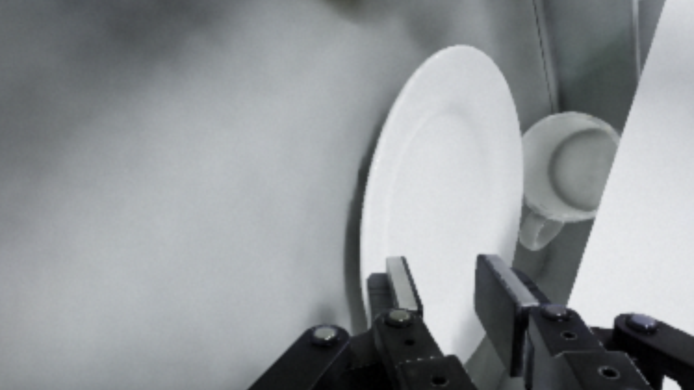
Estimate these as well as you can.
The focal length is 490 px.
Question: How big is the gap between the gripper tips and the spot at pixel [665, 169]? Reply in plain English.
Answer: The straight-line distance between the gripper tips and the spot at pixel [665, 169] is 147 mm.

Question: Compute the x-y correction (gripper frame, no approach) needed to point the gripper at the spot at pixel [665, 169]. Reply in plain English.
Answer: To line the gripper up with the spot at pixel [665, 169] in its own frame, it should move 126 mm right and 21 mm up.

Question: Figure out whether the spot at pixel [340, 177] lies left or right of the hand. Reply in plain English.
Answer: To reach the spot at pixel [340, 177], the hand has to go left.

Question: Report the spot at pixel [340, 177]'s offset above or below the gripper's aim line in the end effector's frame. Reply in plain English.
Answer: In gripper coordinates, the vertical delta from the gripper's pointing axis to the spot at pixel [340, 177] is 22 mm up.

